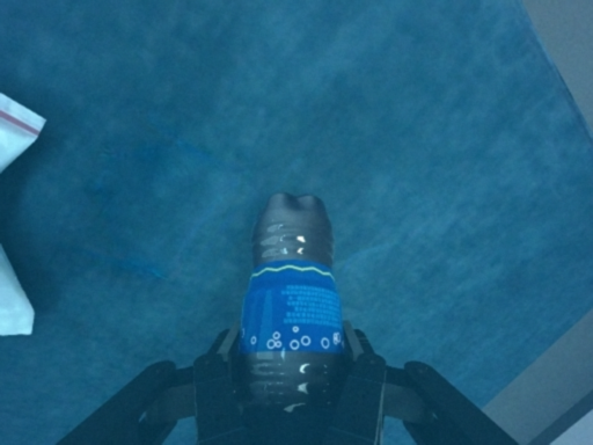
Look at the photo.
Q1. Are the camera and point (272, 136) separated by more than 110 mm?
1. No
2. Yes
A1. 2

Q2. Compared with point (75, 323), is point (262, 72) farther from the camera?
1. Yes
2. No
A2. 2

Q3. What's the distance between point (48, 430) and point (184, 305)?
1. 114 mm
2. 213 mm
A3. 2

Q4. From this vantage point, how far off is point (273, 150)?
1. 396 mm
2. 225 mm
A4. 2

